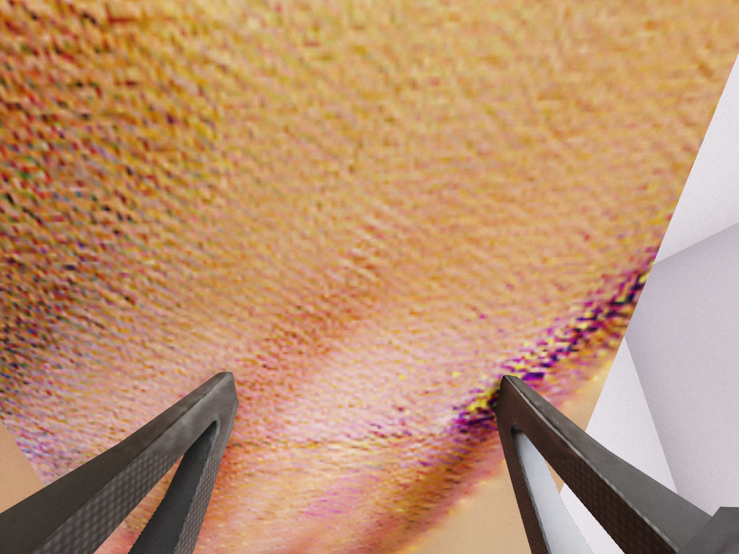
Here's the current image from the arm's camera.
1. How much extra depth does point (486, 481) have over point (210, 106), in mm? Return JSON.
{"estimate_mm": 47}
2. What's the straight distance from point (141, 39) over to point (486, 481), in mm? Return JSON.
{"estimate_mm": 178}
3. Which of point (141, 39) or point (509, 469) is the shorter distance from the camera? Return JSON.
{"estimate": "point (141, 39)"}
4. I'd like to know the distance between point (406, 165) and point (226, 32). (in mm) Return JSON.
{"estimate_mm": 50}
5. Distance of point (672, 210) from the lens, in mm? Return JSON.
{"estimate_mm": 74}
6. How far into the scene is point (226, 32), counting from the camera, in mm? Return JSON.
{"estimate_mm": 62}
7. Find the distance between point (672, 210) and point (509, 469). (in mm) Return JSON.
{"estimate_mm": 89}
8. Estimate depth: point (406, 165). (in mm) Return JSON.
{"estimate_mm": 71}
